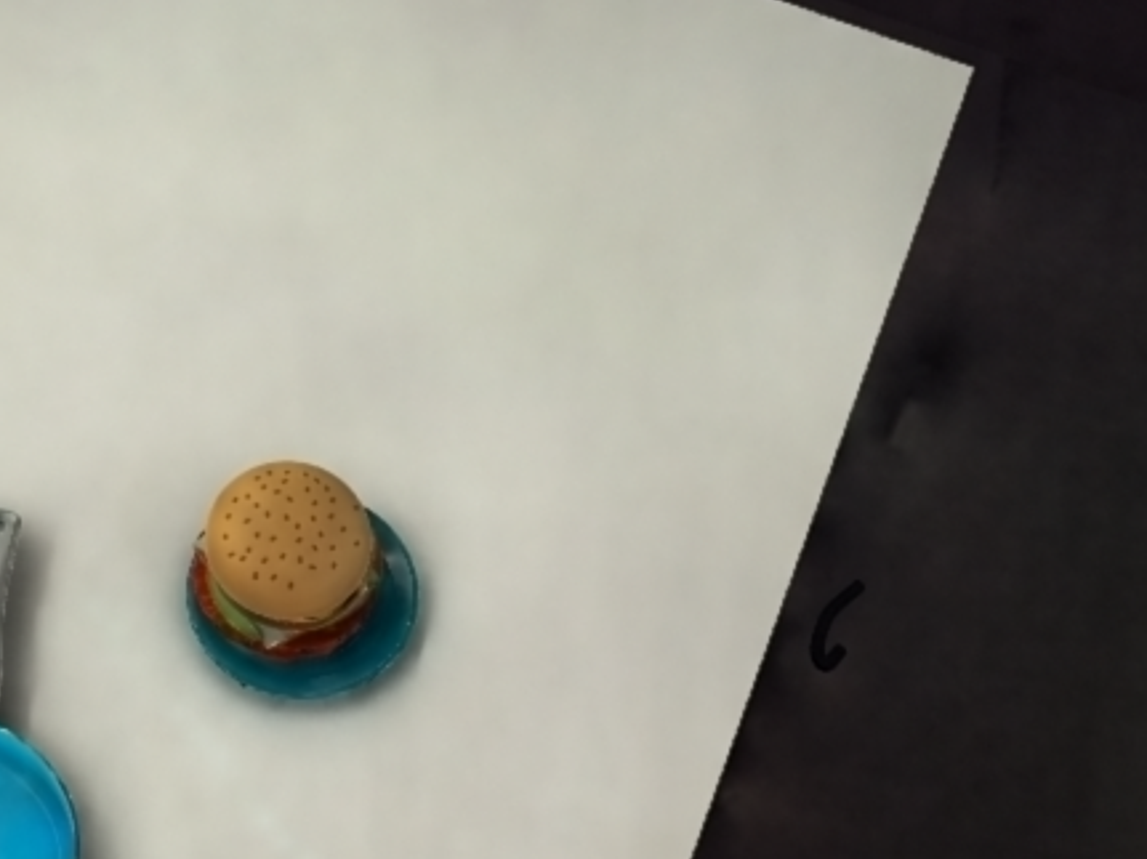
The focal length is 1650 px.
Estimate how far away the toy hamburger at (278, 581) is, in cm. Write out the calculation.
Real span ~ 8.2 cm
Edges: (246, 648), (333, 473)
Apparent span = sqrt((333 - 246)**2 + (648 - 473)**2) = 195 px
Distance = focal length * real span / apparent span = 1650 * 8.2 / 195 = 69.4 cm
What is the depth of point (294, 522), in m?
0.653
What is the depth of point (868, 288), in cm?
79.5
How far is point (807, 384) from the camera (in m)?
0.771
